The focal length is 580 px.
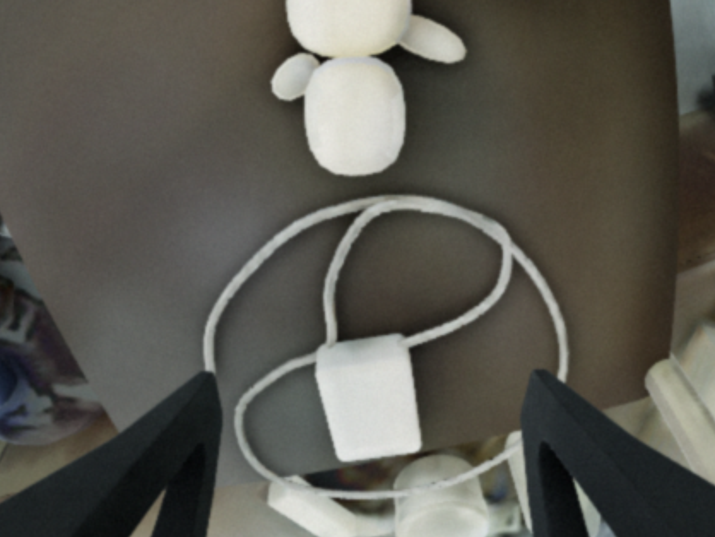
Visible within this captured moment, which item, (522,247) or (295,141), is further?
(522,247)

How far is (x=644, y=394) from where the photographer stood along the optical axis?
32.5 cm

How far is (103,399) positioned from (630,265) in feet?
1.022

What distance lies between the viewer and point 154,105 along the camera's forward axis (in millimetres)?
242

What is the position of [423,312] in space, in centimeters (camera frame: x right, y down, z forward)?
(3.4, 2.2, 29.4)

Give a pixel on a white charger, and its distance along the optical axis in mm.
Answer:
[356, 395], 287 mm

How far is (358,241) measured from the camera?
0.276 m

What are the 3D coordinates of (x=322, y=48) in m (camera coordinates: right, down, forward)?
(-0.013, -0.085, 0.212)

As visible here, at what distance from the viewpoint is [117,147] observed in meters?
0.250

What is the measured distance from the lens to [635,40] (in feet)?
0.756

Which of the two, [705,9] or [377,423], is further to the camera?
[705,9]

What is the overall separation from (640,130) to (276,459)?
279 millimetres

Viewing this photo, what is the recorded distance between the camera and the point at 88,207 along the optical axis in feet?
0.862

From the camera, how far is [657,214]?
27.0 centimetres

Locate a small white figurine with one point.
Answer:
(365, 12)

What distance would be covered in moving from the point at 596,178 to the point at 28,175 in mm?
279

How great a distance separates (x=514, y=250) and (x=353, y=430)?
126 millimetres

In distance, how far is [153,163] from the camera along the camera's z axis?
0.254m

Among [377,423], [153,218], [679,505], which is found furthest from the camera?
[377,423]
